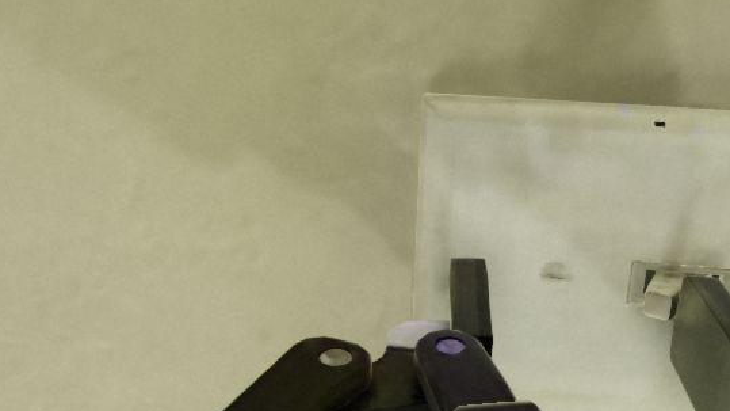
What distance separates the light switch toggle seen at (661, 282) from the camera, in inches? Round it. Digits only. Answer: 6
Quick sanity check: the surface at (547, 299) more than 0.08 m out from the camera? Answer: yes
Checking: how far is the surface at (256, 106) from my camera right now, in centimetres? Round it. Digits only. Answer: 18
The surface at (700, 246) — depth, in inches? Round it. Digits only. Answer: 7
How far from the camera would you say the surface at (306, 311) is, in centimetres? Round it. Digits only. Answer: 19
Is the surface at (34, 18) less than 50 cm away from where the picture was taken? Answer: yes
